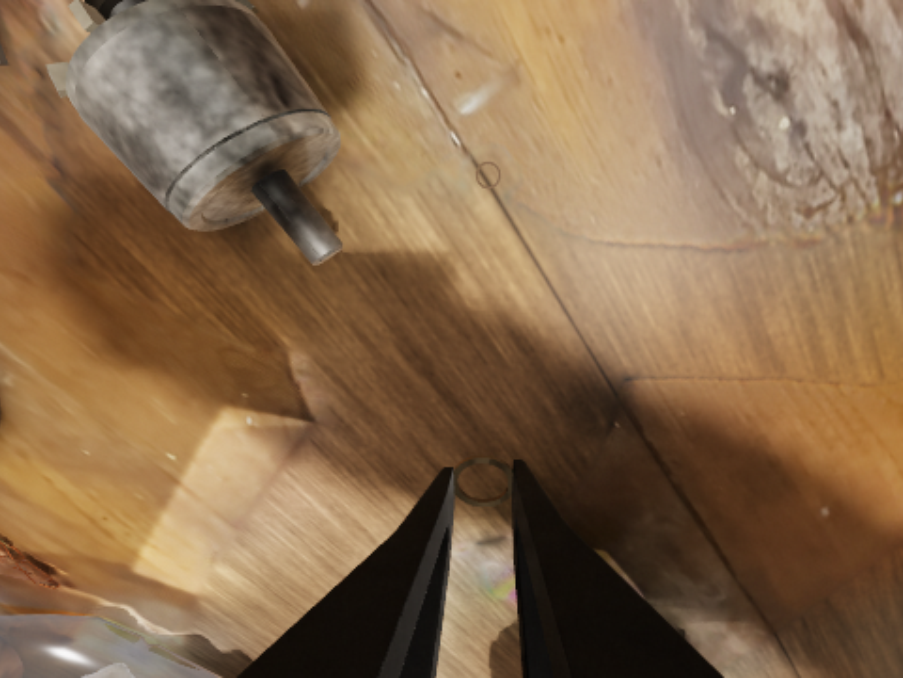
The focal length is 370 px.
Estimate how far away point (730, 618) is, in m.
0.239
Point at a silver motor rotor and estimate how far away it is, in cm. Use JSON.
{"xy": [192, 140], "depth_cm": 8.6}
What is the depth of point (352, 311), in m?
0.158
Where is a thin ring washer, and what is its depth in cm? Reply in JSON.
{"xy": [461, 496], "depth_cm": 11.2}
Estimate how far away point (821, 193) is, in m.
0.136
